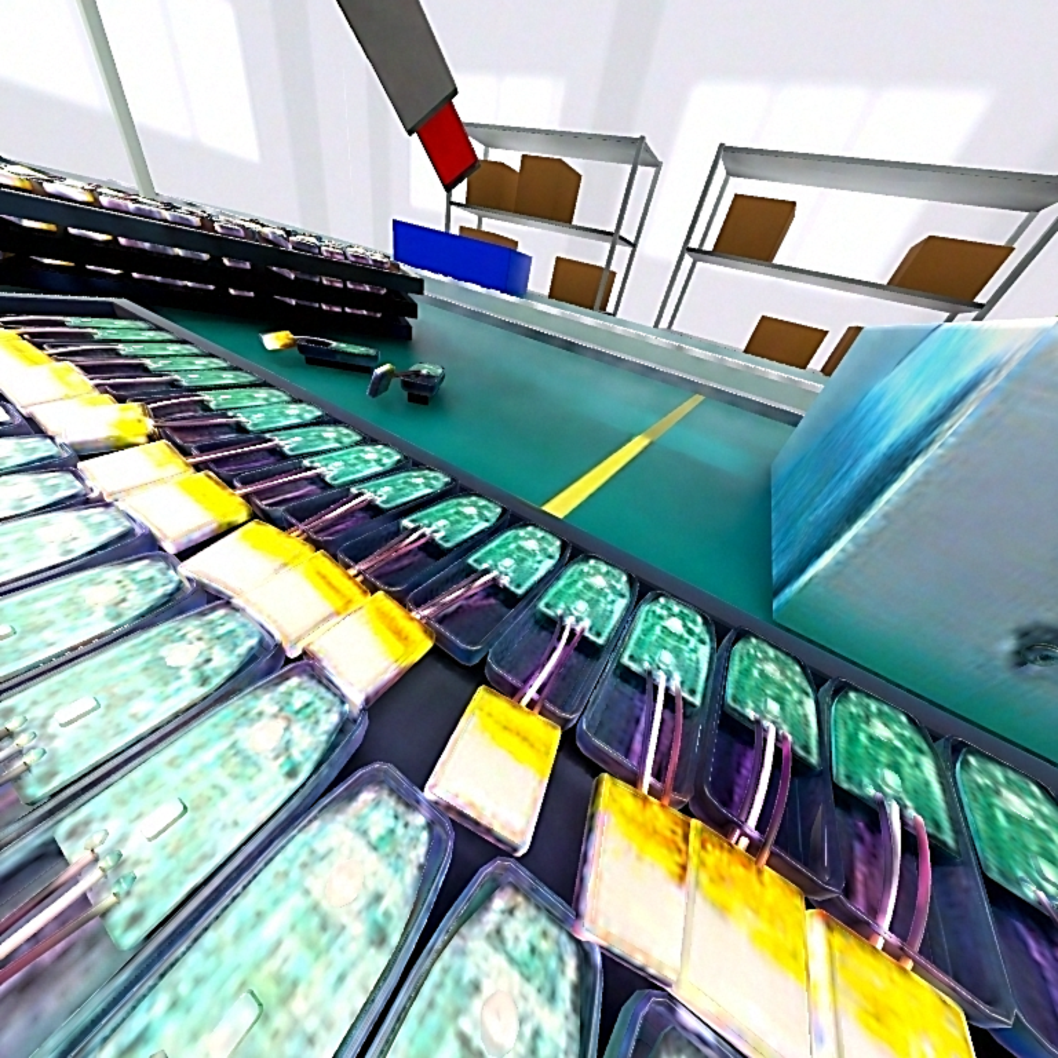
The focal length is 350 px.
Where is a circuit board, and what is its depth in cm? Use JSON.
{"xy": [758, 901], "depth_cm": 4.5}
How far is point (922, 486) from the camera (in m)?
0.09
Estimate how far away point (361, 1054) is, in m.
0.04
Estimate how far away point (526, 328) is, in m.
0.50
